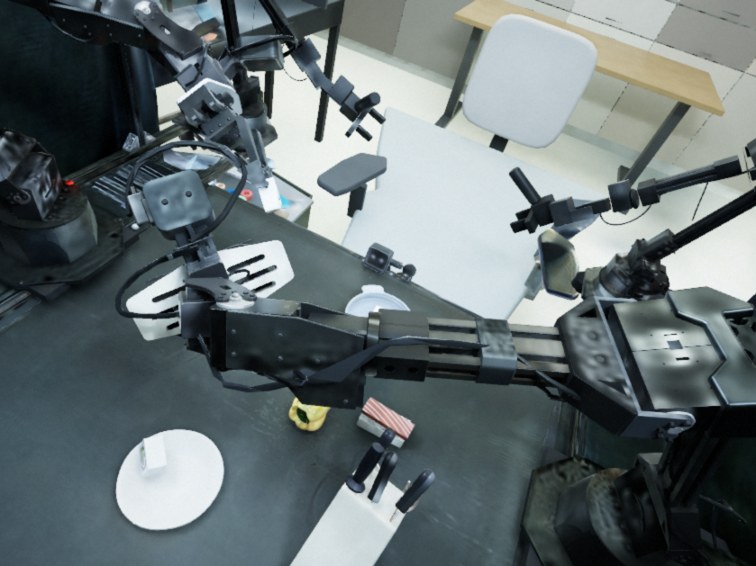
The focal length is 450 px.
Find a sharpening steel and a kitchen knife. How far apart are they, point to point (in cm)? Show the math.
Sharpening steel: pixel (368, 466), depth ≈ 46.4 cm
Kitchen knife: pixel (389, 462), depth ≈ 45.9 cm
Offset across the image ≈ 2.2 cm
Depth offset = 46.4 − 45.9 = 0.5 cm
Distance = √(offset across the image² + depth offset²) = √(2.2² + 0.5²) = 2.3 cm
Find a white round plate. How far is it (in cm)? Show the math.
Location: (157, 495)
Edge pixels: (117, 480), (222, 480)
Size in the image = 222 − 117 = 105 px
Physical size ≈ 12.2 cm
Distance from the camera = focal length × physical size ÷ size in the image = 450 × 12.2 ÷ 105 = 52.3 cm
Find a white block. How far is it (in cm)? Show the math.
Location: (153, 463)
Edge pixels: (149, 437), (155, 474)
Size in the image = √((155 − 149)² + (474 − 437)²) = 37 px
Physical size ≈ 4.5 cm
Distance from the camera = focal length × physical size ÷ size in the image = 450 × 4.5 ÷ 37 = 54.7 cm
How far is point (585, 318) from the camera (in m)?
0.330
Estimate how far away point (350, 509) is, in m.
0.465
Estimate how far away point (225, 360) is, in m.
0.319
